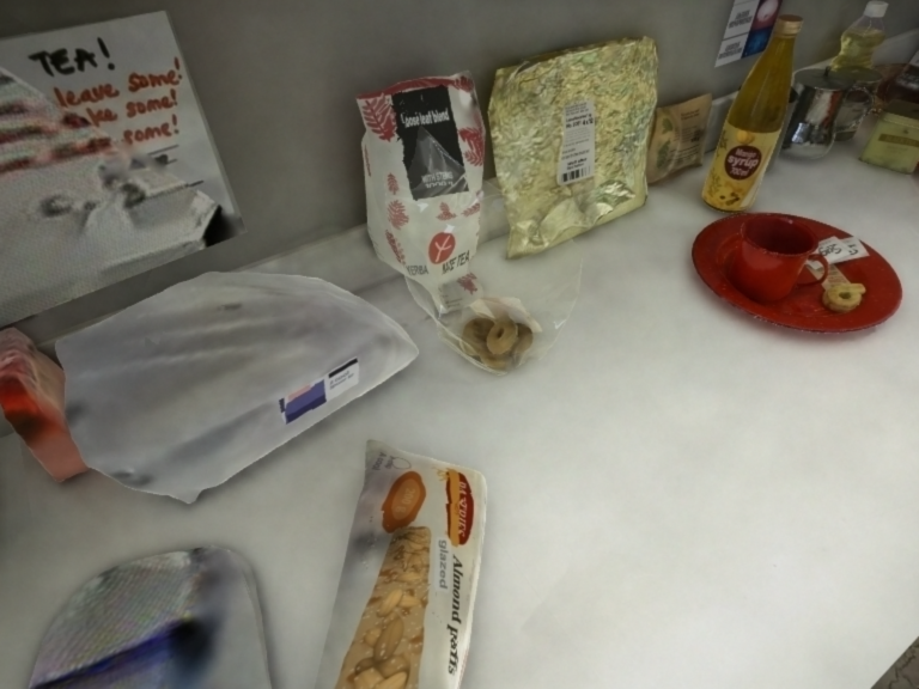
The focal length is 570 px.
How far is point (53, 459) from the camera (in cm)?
55.7
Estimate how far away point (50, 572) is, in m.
0.522
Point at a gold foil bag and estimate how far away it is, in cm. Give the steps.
Location: (589, 103)
Endpoints: (568, 49), (593, 226)
Size in pixels = sqrt((593 - 568)^2 + (226 - 49)^2) = 179 px
Physical size ≈ 24.7 cm
Distance from the camera = focal length * physical size / size in pixels = 570 * 24.7 / 179 = 78.7 cm
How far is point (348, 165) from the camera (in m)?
0.680
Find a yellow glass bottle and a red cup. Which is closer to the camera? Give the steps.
Yellow glass bottle: at (735, 188), depth ≈ 87.4 cm
Red cup: at (760, 260), depth ≈ 72.0 cm
Compare the depths: 72.0 < 87.4
Closer: red cup
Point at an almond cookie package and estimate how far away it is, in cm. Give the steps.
Location: (437, 562)
Endpoints: (343, 563), (476, 592)
Size in pixels = sqrt((476 - 343)^2 + (592 - 563)^2) = 136 px
Physical size ≈ 10.6 cm
Distance from the camera = focal length * physical size / size in pixels = 570 * 10.6 / 136 = 44.4 cm
